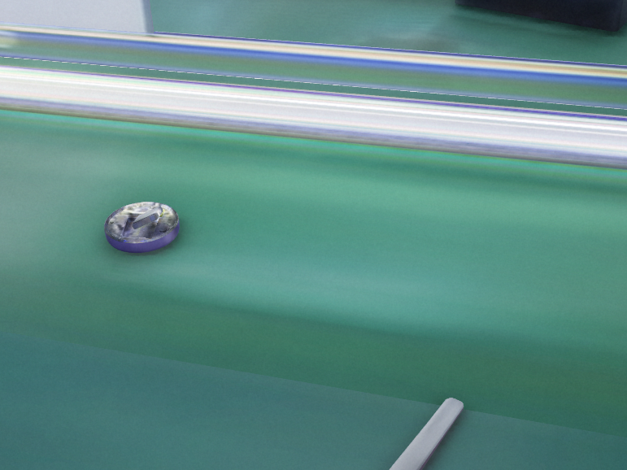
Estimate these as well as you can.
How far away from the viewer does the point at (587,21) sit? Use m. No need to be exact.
Roughly 0.76m.
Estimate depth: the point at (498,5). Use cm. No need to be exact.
Roughly 80cm.
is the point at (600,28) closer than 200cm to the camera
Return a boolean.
True
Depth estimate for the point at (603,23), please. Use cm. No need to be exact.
Roughly 76cm.
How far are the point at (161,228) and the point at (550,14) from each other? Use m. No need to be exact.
Roughly 0.41m.
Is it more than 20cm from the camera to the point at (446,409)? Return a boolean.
True
